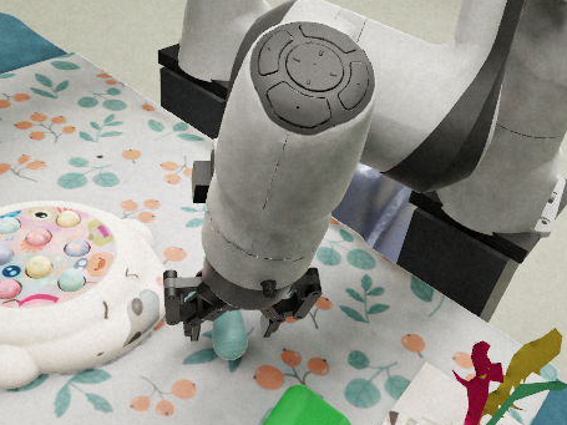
point 161,307 camera depth ... 614 millimeters
farther target (point 504,310, point 540,89) ... point 504,310
estimated depth of point 1,80 ... 943 millimeters
camera-nearest of point 466,345 and point 358,216 ... point 466,345
